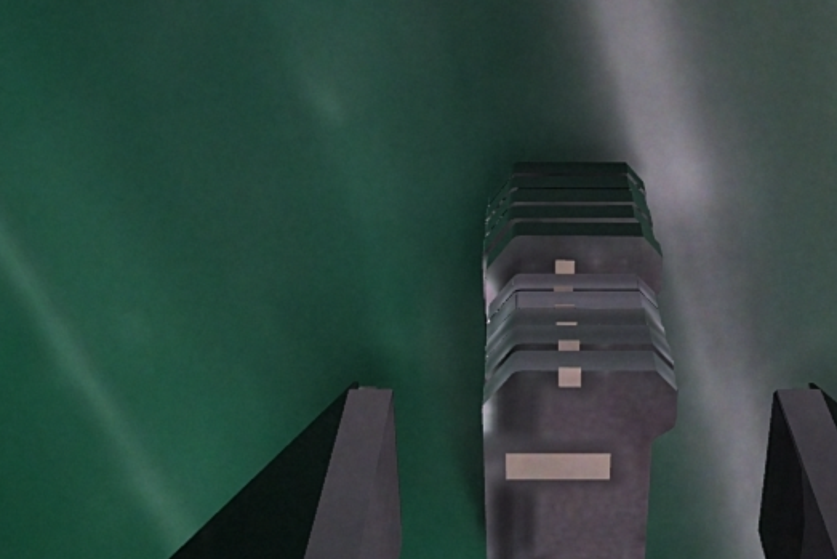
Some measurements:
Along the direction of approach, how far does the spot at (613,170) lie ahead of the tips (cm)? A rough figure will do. 1 cm
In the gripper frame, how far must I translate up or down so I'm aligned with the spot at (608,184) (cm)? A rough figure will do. Up 4 cm
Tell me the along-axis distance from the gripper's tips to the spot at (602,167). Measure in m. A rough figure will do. 0.01 m
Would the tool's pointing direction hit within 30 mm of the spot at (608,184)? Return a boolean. False
